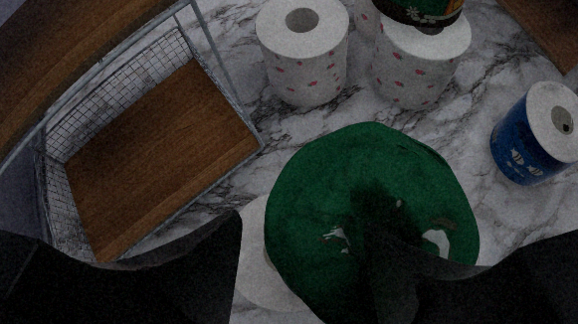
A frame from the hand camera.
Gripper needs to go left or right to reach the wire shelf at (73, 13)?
left
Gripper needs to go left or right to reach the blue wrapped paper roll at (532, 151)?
right
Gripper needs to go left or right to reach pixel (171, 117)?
left
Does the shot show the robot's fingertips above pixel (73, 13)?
no
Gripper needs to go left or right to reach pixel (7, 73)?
left
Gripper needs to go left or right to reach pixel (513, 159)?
right
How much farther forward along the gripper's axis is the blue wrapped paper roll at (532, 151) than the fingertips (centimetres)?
about 12.8 cm
